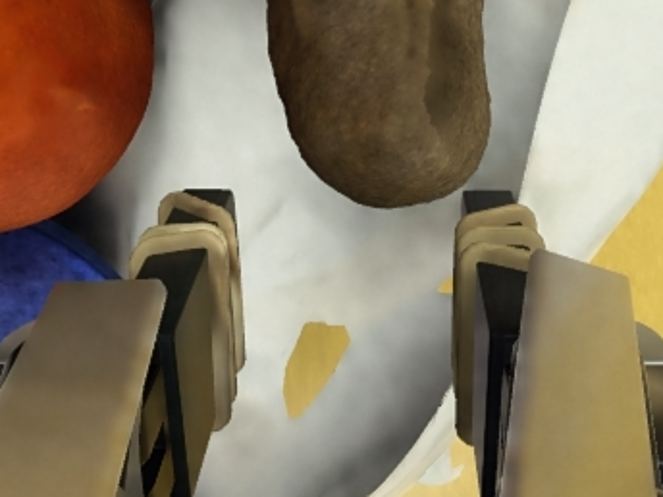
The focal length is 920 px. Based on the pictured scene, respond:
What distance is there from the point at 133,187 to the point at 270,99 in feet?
0.170

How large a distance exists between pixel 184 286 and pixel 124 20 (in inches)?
4.66

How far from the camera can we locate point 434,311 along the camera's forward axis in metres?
0.226

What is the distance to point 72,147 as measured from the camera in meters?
0.194

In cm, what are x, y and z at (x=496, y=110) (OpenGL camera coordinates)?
(3.9, 3.2, -21.2)

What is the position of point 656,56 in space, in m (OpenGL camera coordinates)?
(0.066, 0.039, -0.181)

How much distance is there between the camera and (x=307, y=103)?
151mm

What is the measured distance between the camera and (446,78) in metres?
0.146

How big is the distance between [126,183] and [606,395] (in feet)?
0.674

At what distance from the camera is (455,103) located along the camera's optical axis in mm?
148

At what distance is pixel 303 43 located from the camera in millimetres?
153

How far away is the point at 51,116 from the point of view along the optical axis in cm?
18.7

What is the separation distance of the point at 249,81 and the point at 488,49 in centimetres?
5.7

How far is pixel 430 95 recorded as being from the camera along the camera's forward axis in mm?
144

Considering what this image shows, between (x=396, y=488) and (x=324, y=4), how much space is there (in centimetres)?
10.7

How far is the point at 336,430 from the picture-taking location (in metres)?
0.244

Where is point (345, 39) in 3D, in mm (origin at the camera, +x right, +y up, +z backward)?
(2, 34, -148)

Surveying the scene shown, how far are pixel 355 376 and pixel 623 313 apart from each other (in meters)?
0.166
